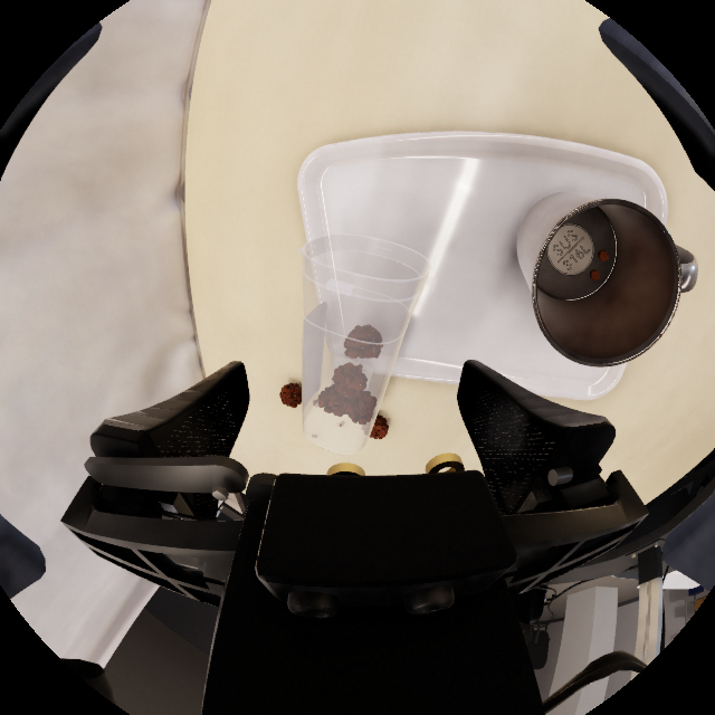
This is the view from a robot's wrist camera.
Tell me how far into the scene the steel mug located at (x=602, y=276) sits, measured from the camera. Answer in cm.
Answer:
14.7
how far away is the clear container located at (x=339, y=287) from the camera in this shot
Answer in cm.
Answer:
14.2
which one closer to camera, the point at (x=520, y=97) or the point at (x=553, y=371)?
Answer:
point at (x=520, y=97)
Can you tell me which is farther away, the point at (x=333, y=59) or the point at (x=245, y=588)?
Answer:
point at (x=333, y=59)
How far back from the lens is the point at (x=467, y=172) (cm)?
Answer:
15.2
How far from the camera would you say the point at (x=330, y=94) is (cm)?
Answer:
14.9
From this vantage point, how far off is the point at (x=251, y=159) (cm)?
Answer:
19.9
How far from the clear container located at (x=339, y=287) is the steel mug located at (x=602, y=276) (cm)?
Answer:
18.0
